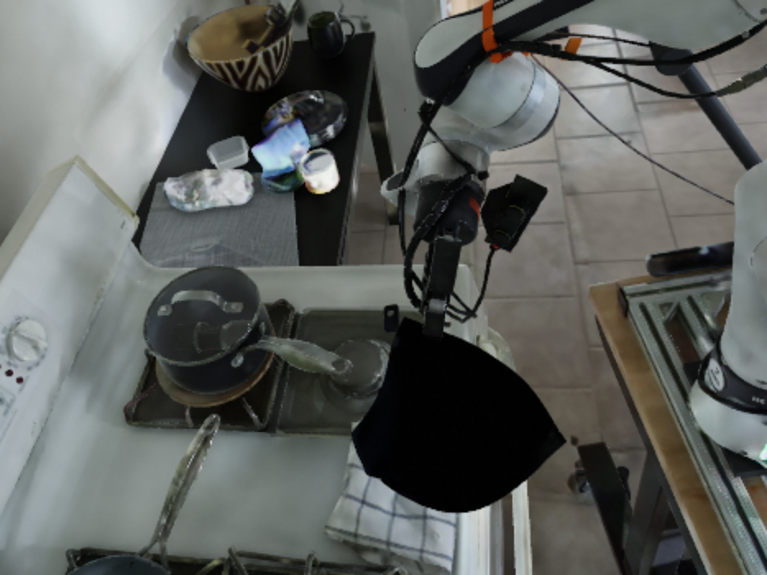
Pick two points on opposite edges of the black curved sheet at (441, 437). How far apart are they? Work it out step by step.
Real size ≈ 16.8 cm
Opposite edges: (410, 499), (487, 351)
Size in the image = sqrt((487 - 410)^2 + (499 - 351)^2) = 167 px
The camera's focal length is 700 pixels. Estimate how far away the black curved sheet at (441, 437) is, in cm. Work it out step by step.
Distance from the camera = focal length * real size / size in the image = 700 * 16.8 / 167 = 70.4 cm
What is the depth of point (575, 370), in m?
1.938
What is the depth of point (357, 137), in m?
1.676
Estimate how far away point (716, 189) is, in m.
2.298
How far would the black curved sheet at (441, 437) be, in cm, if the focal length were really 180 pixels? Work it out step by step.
Distance from the camera = focal length * real size / size in the image = 180 * 16.8 / 167 = 18.1 cm
